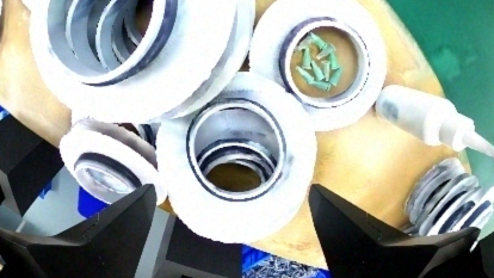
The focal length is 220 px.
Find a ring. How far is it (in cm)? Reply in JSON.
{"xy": [170, 164], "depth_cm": 14.7}
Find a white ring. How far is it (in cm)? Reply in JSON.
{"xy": [99, 153], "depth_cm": 15.0}
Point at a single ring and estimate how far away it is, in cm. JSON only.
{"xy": [265, 60], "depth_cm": 14.2}
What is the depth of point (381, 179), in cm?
20.3
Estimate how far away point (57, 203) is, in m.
1.258
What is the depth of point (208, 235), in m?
0.172
